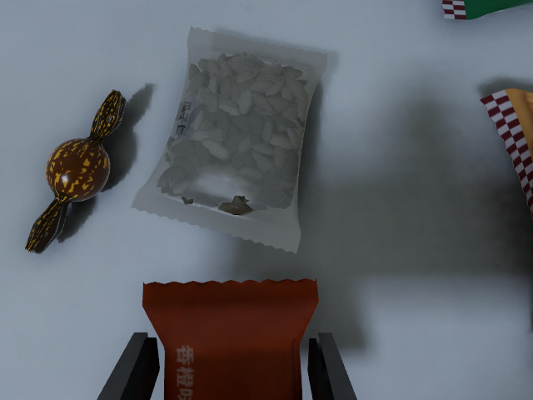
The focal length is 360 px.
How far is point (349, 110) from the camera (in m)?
0.175
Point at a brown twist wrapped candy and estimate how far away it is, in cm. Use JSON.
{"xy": [87, 165], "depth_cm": 14.7}
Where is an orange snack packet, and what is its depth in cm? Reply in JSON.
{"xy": [196, 319], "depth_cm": 10.4}
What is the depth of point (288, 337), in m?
0.100
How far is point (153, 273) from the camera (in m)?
0.159
